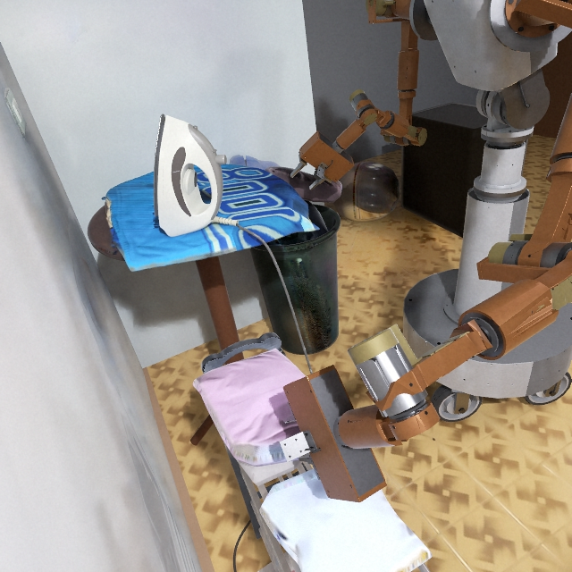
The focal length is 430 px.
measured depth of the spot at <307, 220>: 102.1 centimetres.
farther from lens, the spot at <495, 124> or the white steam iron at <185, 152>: The spot at <495, 124>.
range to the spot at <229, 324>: 136.8 centimetres.
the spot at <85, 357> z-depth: 67.8 centimetres.
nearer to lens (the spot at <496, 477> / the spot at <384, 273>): The spot at <496, 477>.
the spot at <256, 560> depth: 121.7 centimetres.
